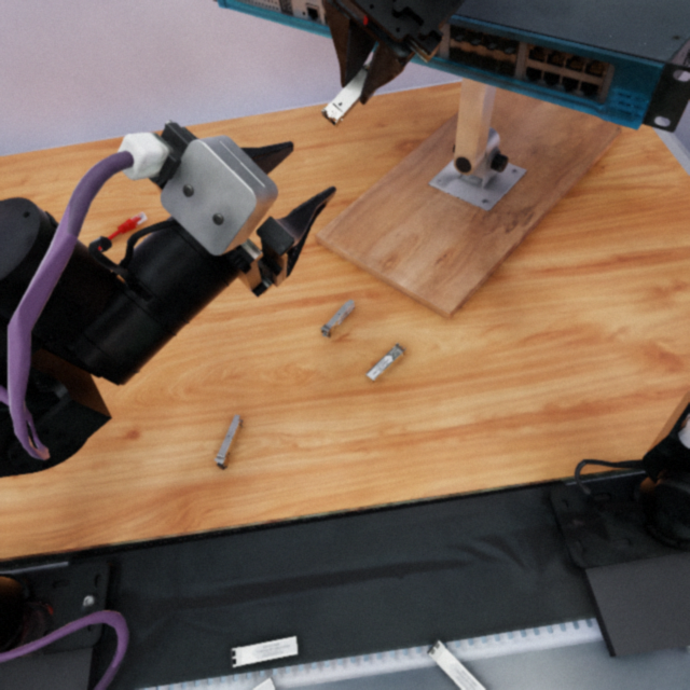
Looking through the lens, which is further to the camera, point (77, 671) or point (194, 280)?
point (77, 671)

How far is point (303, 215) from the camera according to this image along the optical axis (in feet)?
1.126

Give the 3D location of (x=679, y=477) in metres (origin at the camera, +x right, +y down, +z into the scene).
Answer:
(0.230, 0.091, 0.347)

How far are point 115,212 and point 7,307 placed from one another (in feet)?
1.980

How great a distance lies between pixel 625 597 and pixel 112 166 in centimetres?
48.1

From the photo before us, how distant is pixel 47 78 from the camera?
834 millimetres

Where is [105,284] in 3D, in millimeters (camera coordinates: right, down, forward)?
(-132, -34, 278)

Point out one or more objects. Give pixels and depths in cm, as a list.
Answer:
- silver transceiver module (336, 114): 37.6 cm

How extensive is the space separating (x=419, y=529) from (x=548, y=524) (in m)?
0.118

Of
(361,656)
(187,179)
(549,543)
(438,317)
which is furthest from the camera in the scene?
(438,317)

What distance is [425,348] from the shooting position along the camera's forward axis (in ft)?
1.941

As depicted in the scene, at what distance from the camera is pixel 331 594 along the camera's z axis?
0.454m

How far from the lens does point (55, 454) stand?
30.8cm

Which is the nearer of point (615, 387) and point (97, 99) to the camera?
point (615, 387)

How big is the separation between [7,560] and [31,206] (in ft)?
1.422

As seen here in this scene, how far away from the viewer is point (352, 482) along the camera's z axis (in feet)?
1.683

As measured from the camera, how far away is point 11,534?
0.520m

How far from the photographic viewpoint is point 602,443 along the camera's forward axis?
1.669ft
